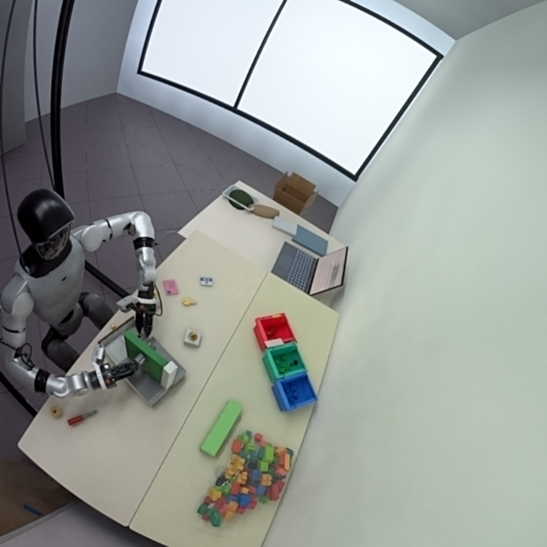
1. Quick one: how much further out is the green block near x=220, y=424 than the point at x=70, y=395?
20 cm
2. The point at x=298, y=385 and the point at x=202, y=479: which one is nearer to the camera?
the point at x=202, y=479
3. Tell me the distance between the green bin near x=289, y=349 and the point at x=70, y=395.
74 cm
